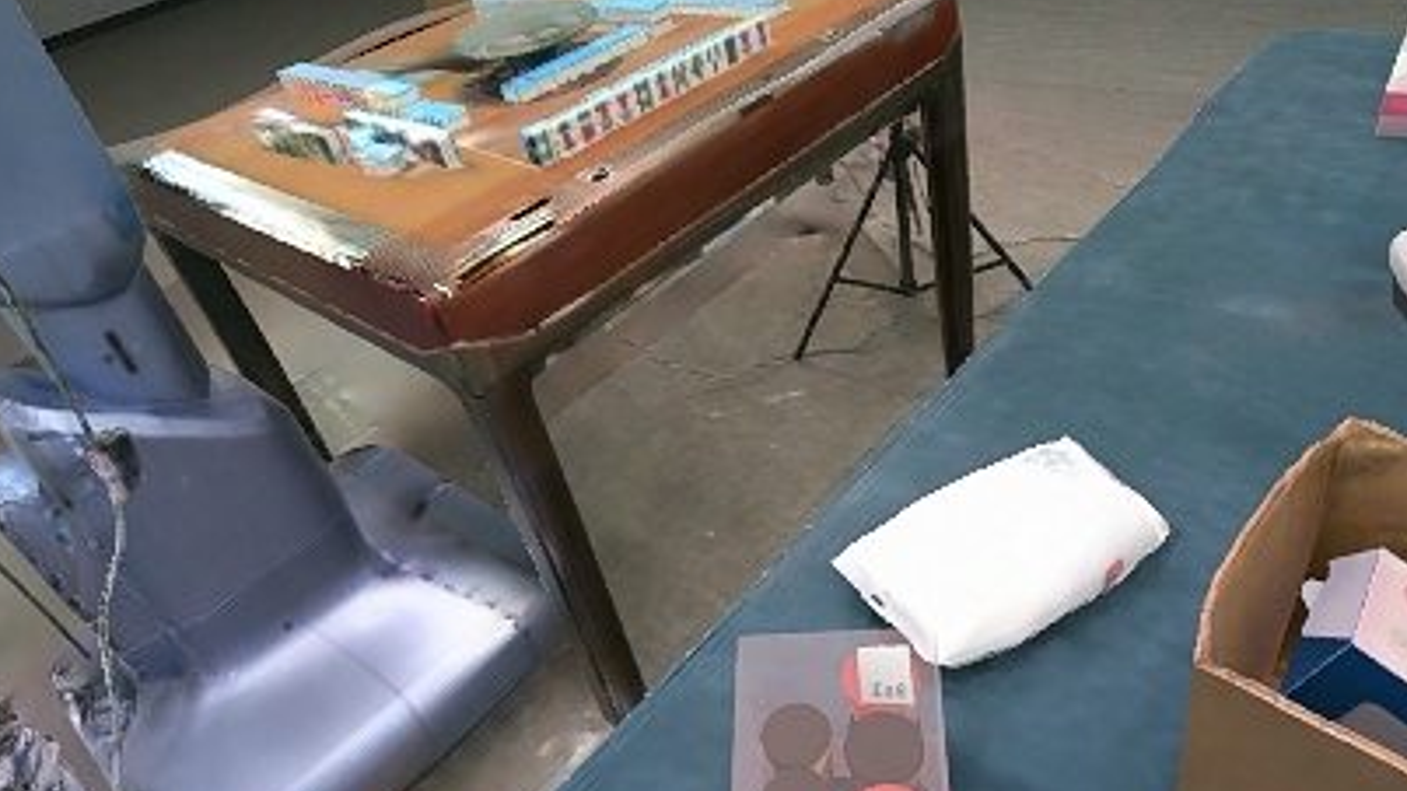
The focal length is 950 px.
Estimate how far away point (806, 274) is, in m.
2.294
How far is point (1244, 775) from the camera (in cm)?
32.1
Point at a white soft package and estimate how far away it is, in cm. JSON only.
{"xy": [967, 558], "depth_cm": 50.2}
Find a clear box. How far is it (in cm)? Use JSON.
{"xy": [806, 743], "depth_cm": 38.6}
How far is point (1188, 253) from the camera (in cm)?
75.9
